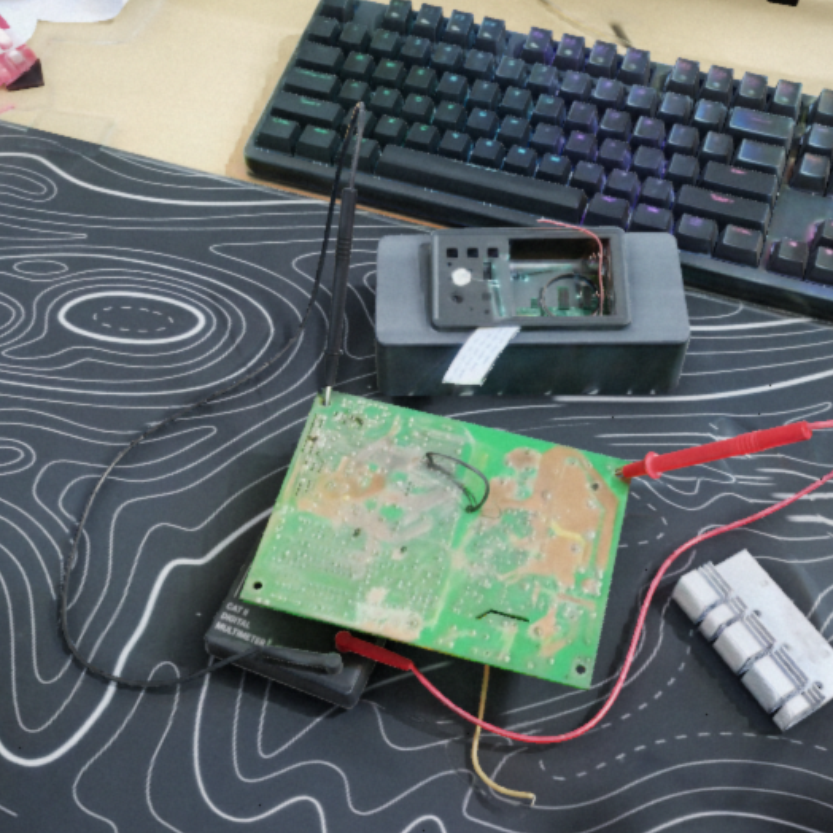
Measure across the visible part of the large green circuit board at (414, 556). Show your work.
Actual size: about 14.5 cm
Edge pixels: (268, 522), (607, 602)
Size in pixels = sqrt((607 - 268)^2 + (602 - 522)^2) = 348 px
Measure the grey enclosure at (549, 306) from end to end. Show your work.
Actual size: about 15.1 cm
Edge pixels: (375, 308), (686, 306)
Size in pixels = sqrt((686 - 375)^2 + (308 - 306)^2) = 311 px
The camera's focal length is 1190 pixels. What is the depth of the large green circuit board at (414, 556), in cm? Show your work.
Distance = focal length * actual size / size in pixels = 1190 * 14.5 / 348 = 49.6 cm
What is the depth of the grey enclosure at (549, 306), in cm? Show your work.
Distance = focal length * actual size / size in pixels = 1190 * 15.1 / 311 = 57.8 cm
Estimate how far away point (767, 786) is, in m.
0.493
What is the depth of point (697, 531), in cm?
55.7
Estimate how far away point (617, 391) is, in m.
0.597
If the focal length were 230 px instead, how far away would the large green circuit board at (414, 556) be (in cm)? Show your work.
Distance = focal length * actual size / size in pixels = 230 * 14.5 / 348 = 9.6 cm
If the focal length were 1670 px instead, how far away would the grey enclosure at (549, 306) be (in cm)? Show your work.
Distance = focal length * actual size / size in pixels = 1670 * 15.1 / 311 = 81.1 cm
